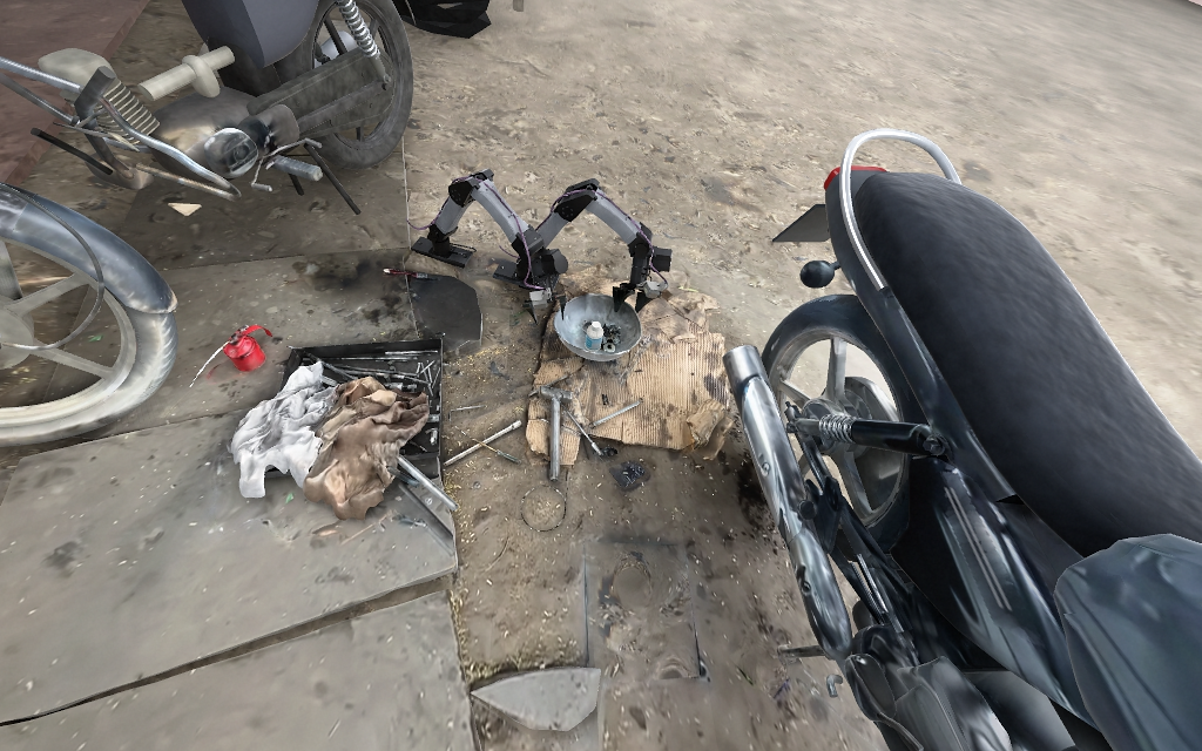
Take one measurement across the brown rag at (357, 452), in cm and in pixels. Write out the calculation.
Actual span ≈ 30.5 cm
Opposite edges: (331, 504), (390, 388)
Span in the image = sqrt((390 - 331)^2 + (504 - 388)^2) = 130 px
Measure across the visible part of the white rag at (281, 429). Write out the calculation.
Actual span ≈ 37.3 cm
Opposite edges: (248, 497), (316, 362)
Span in the image = sqrt((316 - 248)^2 + (497 - 362)^2) = 151 px
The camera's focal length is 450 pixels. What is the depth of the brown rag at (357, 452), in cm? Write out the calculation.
Distance from the camera = focal length * actual span / span in the image = 450 * 30.5 / 130 = 105.6 cm
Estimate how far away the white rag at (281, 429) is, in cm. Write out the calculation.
Distance from the camera = focal length * actual span / span in the image = 450 * 37.3 / 151 = 111.2 cm
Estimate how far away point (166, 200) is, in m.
1.601
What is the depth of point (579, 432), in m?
1.372
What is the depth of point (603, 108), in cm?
258.8
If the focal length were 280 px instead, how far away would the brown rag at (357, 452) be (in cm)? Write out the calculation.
Distance from the camera = focal length * actual span / span in the image = 280 * 30.5 / 130 = 65.7 cm
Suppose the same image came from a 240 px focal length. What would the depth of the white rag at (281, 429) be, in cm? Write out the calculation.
Distance from the camera = focal length * actual span / span in the image = 240 * 37.3 / 151 = 59.3 cm
